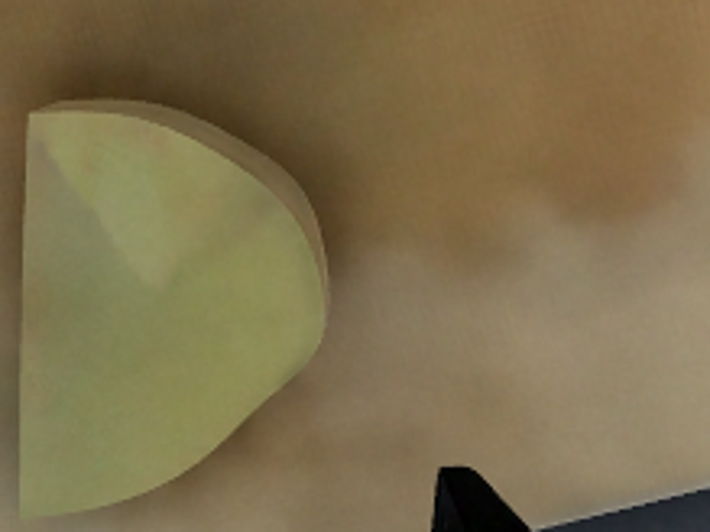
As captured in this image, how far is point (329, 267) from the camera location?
159 millimetres

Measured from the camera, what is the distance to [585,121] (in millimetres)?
154

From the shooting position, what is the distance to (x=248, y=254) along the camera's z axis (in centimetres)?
15.1

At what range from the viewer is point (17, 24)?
0.470 ft

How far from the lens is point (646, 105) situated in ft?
0.51

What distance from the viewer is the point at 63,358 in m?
0.15

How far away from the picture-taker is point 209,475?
0.17m

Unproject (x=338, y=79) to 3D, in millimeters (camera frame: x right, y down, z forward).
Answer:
(-2, -22, 149)

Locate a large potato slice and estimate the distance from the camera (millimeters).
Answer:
[150,274], 151 millimeters

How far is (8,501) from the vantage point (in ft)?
0.55

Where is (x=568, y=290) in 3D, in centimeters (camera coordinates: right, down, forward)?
(2.6, 0.3, 16.3)
